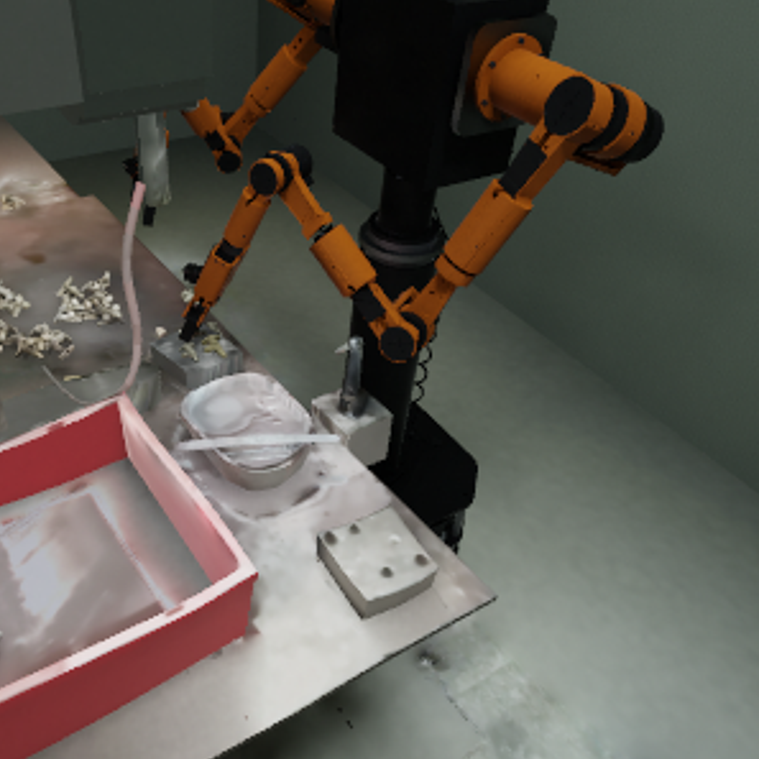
Edge to edge, how wide is the block at column 397, row 563? Report lengths in cm. Roughly is fine.
14cm
How far away does the tray at column 282, row 415 sit from the point where this was shot? Report lengths in cm. Roughly is fine.
131cm
